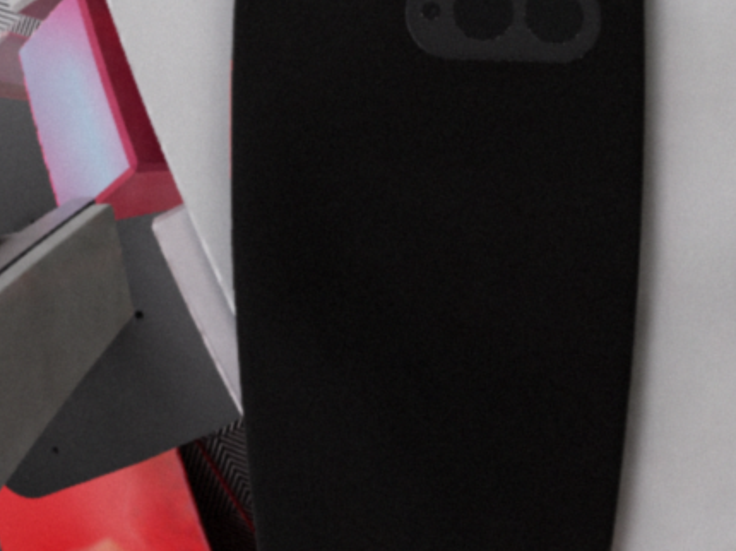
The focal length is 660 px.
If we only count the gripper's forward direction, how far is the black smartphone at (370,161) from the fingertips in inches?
1.4

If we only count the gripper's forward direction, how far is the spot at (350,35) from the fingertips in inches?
1.7

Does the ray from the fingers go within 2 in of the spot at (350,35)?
yes

